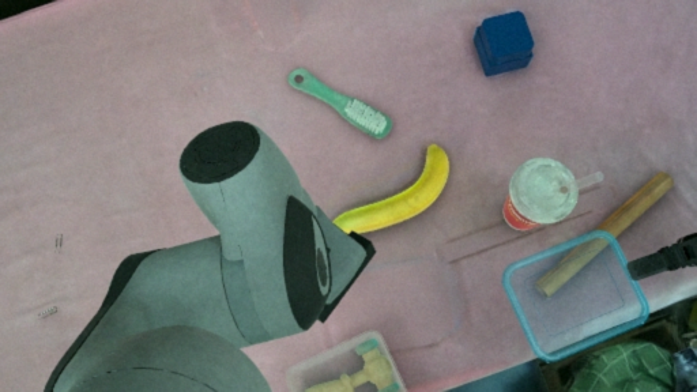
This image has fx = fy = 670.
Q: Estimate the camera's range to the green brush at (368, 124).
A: Approx. 96.1 cm
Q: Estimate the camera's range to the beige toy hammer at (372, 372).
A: Approx. 85.1 cm
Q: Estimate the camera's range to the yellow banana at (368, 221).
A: Approx. 90.8 cm
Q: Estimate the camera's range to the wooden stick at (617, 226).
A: Approx. 91.0 cm
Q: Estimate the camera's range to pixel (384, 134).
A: Approx. 97.0 cm
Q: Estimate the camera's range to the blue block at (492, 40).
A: Approx. 95.0 cm
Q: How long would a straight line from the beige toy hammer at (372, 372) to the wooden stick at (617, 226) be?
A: Approx. 38.4 cm
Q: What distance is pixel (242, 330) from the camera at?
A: Approx. 52.2 cm
